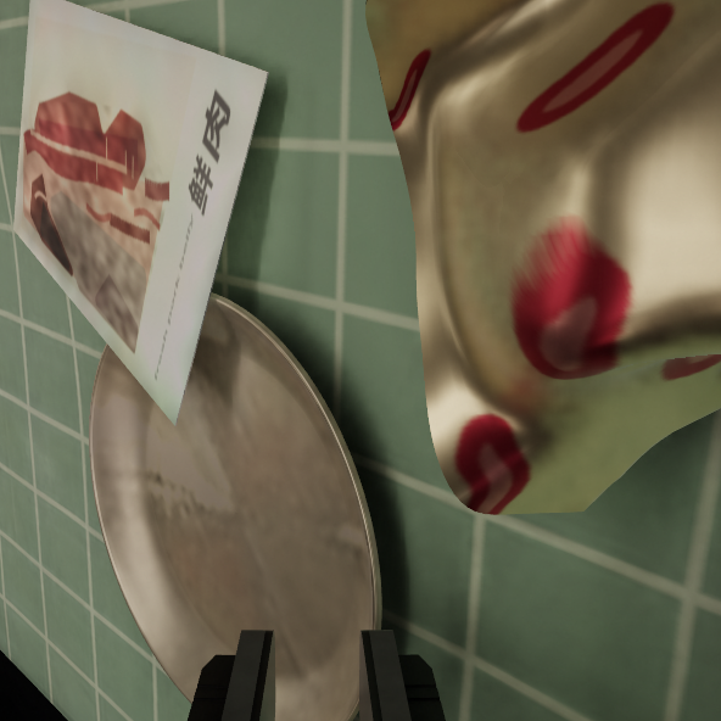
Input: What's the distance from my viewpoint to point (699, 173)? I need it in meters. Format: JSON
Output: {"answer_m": 0.072}
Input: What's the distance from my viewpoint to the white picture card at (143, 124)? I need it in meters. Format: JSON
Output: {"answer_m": 0.241}
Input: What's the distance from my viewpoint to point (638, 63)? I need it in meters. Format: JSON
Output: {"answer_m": 0.079}
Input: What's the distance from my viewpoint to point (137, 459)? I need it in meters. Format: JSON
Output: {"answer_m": 0.287}
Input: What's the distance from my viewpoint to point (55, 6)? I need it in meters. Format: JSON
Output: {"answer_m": 0.275}
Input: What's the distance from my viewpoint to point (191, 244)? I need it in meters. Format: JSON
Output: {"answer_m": 0.224}
